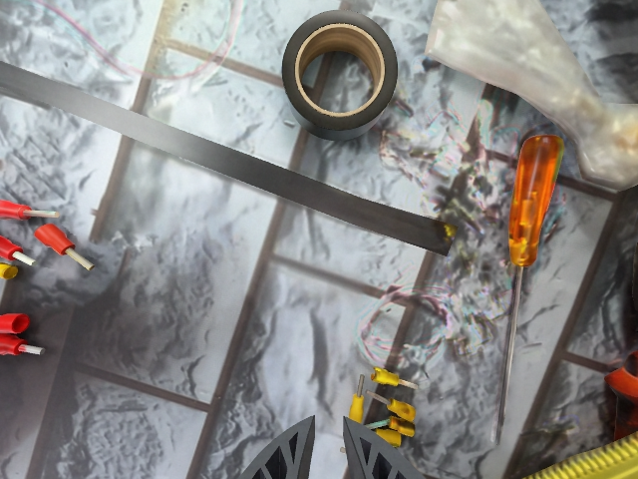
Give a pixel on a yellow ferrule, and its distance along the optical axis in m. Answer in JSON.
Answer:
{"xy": [408, 429], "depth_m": 0.165}

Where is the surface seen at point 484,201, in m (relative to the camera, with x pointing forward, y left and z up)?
(0.165, -0.095, 0.022)

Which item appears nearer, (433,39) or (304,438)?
(304,438)

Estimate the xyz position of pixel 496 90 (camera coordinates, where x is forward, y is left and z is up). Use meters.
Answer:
(0.161, -0.099, 0.083)

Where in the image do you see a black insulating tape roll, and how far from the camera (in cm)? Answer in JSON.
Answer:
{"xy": [369, 37], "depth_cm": 14.0}

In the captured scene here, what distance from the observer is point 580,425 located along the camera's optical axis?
6.86 inches

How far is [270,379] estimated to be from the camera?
171 millimetres

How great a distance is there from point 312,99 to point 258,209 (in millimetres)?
68

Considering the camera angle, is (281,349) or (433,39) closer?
(433,39)

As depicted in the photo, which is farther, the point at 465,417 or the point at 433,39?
the point at 465,417

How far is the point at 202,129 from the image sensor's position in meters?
0.162

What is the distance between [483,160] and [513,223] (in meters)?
0.039

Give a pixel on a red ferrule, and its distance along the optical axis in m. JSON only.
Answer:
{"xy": [7, 345], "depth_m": 0.160}

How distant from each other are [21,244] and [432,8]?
26.7cm

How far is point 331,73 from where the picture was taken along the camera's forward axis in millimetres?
160

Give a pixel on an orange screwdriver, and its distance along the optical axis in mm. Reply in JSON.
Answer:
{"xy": [536, 199], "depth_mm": 148}

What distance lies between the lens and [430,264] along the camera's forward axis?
0.549 ft

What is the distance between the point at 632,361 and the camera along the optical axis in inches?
6.31

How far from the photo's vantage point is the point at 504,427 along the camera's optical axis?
17.4 centimetres

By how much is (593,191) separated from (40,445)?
14.12 inches

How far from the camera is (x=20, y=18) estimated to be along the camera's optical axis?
15.8 cm
